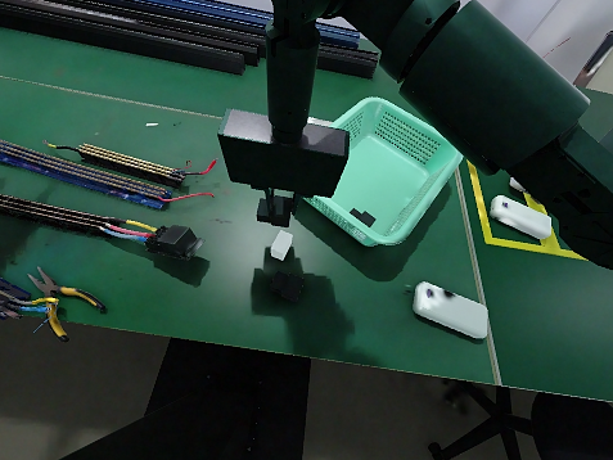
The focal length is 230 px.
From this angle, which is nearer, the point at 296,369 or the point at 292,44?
the point at 292,44

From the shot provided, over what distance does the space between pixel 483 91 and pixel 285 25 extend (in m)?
0.146

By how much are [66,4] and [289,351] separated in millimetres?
1320

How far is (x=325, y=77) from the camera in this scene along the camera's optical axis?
86.6 cm

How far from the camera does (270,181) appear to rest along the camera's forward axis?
32.9 cm

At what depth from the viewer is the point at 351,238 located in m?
0.573

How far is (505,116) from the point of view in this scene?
13.5 centimetres

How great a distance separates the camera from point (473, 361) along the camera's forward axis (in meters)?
0.472

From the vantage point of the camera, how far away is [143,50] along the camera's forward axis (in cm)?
78.9

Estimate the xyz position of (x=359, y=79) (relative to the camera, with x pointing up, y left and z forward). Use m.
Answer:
(0.563, -0.197, 0.886)

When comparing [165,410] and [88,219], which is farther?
[88,219]

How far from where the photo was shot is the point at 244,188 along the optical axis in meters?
0.606

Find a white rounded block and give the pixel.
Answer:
[455,312]

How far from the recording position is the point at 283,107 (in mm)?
222

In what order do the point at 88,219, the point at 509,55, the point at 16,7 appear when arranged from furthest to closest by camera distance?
the point at 16,7
the point at 88,219
the point at 509,55

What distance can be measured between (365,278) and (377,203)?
0.212 m

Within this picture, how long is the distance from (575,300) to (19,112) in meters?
1.506

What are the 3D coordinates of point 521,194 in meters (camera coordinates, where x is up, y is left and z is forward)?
(0.106, -0.650, 0.705)
